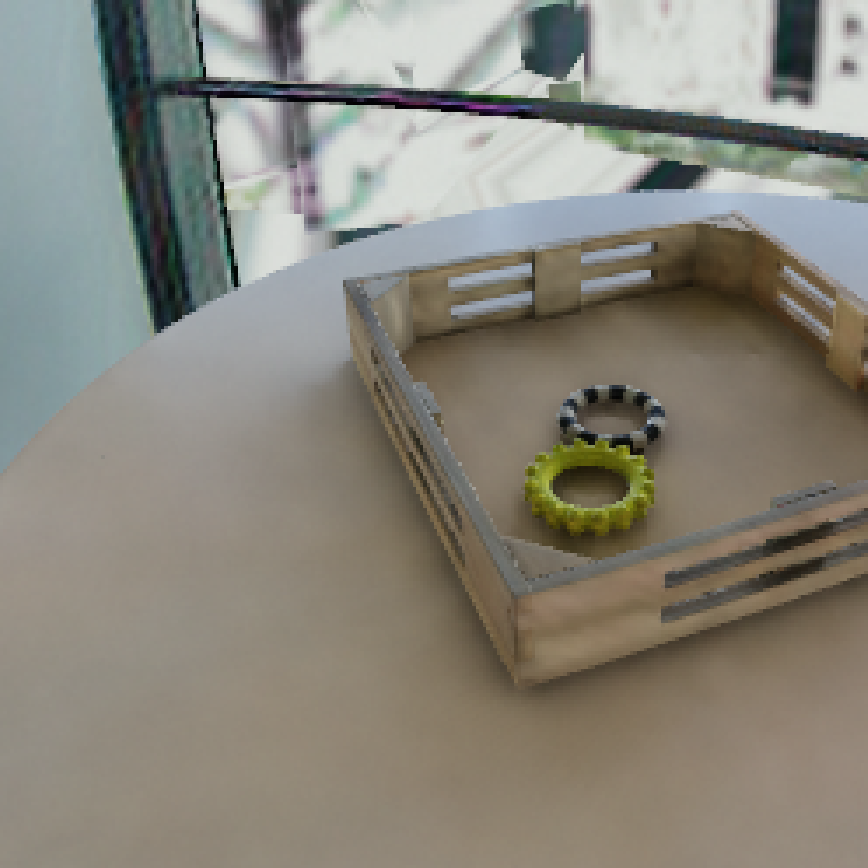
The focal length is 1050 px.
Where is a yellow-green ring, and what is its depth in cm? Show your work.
Position in the image: (544, 505)
Edge pixels: (525, 486), (653, 486)
Size in the image = 653 - 525 = 128 px
Actual size ≈ 6.4 cm
Distance = focal length · actual size / size in the image = 1050 · 6.4 / 128 = 52.5 cm
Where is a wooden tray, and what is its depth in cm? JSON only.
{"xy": [747, 411], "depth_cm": 59.9}
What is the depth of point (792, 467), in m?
0.55
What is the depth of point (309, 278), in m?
0.75
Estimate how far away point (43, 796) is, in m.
0.37
